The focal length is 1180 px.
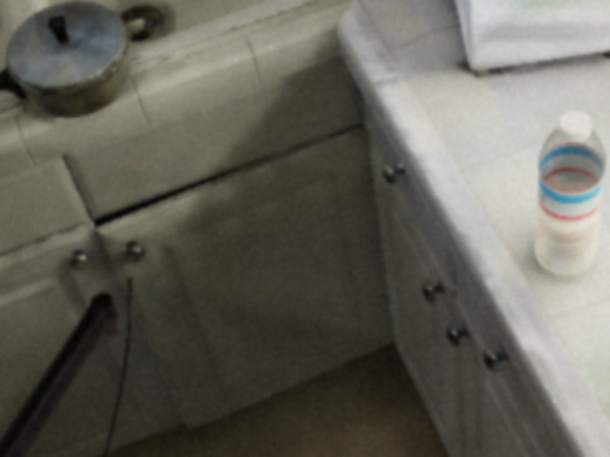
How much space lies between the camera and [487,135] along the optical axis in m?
1.386

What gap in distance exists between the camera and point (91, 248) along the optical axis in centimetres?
169.6

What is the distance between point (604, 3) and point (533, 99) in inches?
5.43

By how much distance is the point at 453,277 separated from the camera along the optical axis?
1506mm

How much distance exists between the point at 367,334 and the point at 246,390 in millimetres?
241

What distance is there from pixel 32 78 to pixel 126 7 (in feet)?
1.619

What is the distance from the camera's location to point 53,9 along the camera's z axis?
4.976 ft

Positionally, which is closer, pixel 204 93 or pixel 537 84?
pixel 537 84

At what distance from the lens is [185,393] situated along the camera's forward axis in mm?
2033

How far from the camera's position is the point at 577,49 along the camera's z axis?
4.607 ft

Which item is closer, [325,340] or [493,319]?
[493,319]

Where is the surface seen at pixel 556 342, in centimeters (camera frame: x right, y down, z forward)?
(25.8, 11.7, 121.0)

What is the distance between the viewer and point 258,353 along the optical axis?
2033 mm

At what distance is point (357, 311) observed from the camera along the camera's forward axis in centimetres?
206.2

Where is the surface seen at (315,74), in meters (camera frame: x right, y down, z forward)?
(0.014, -0.208, 1.593)

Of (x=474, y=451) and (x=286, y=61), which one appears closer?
(x=286, y=61)

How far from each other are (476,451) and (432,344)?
172 millimetres
